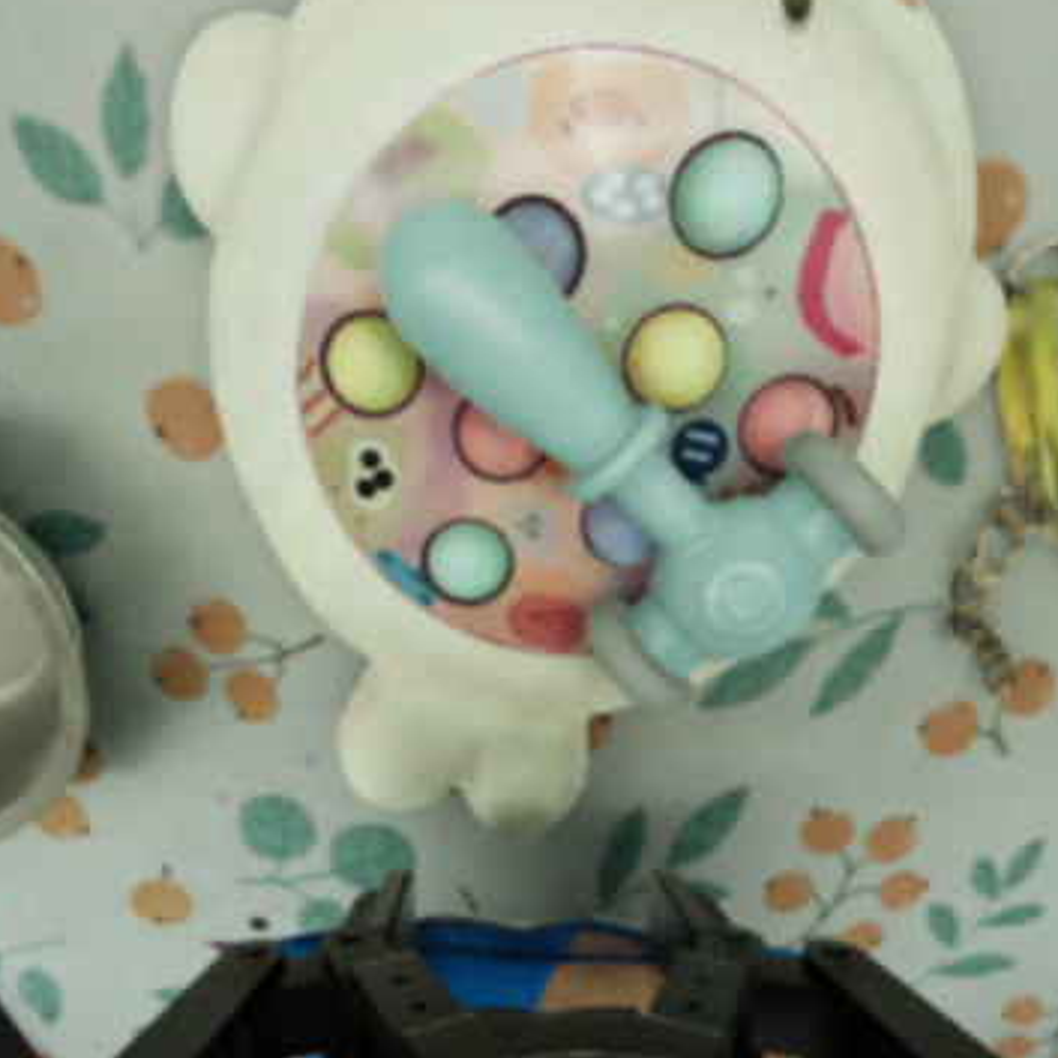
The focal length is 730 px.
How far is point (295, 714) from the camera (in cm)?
26.6
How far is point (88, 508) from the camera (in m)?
0.235
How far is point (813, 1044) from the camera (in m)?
0.139
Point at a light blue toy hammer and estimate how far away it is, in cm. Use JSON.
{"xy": [573, 415], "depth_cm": 15.0}
